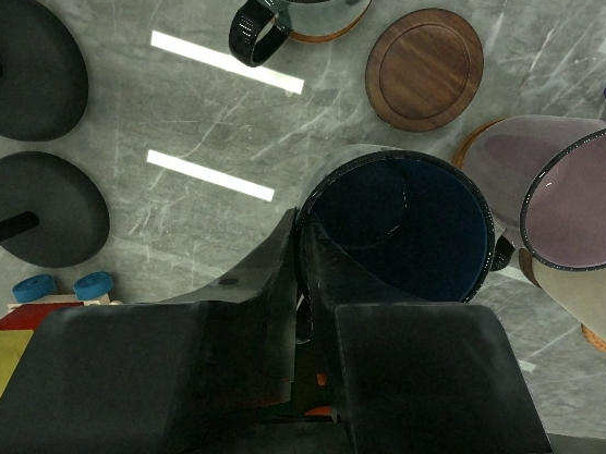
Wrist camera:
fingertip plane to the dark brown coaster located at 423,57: 0.136 metres
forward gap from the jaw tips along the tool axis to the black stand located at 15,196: 0.080 metres
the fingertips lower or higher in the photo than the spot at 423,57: lower
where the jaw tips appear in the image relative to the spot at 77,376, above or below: above
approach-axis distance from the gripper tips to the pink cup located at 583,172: 0.054 metres
